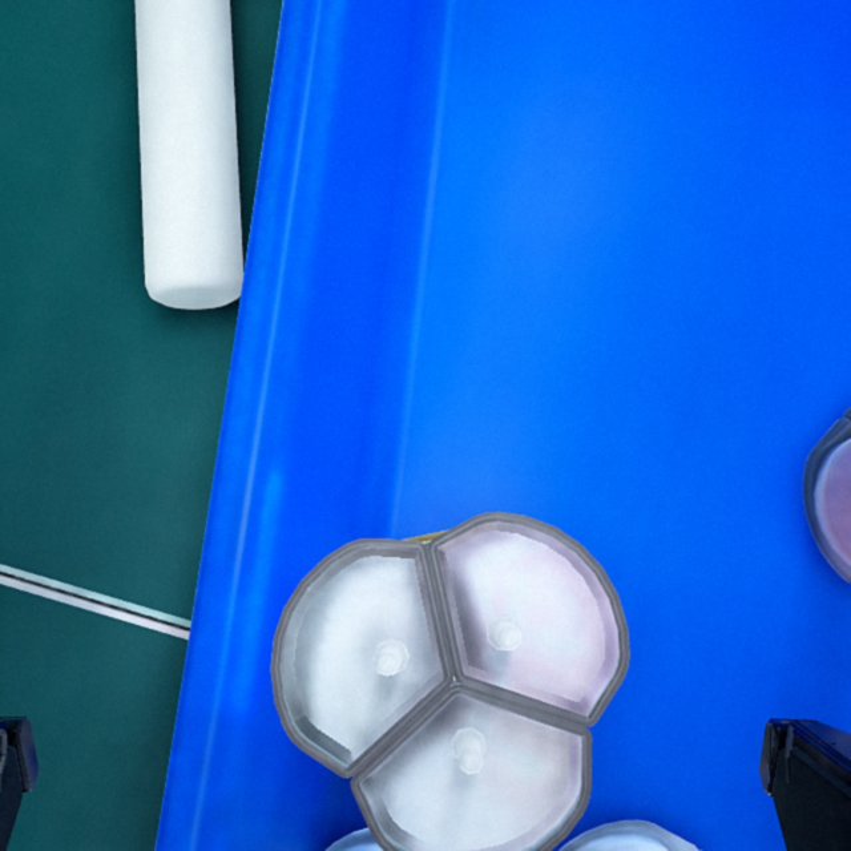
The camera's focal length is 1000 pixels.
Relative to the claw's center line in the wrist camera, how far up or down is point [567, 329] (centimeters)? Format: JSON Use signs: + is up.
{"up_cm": 0.3}
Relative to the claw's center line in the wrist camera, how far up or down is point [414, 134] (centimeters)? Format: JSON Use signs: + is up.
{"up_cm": 3.3}
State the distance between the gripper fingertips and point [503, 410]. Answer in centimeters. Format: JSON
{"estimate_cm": 9.4}
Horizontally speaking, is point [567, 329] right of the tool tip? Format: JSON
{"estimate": true}
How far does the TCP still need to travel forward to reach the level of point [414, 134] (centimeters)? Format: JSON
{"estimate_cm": 11.6}
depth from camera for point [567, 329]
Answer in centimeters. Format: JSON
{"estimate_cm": 16.6}
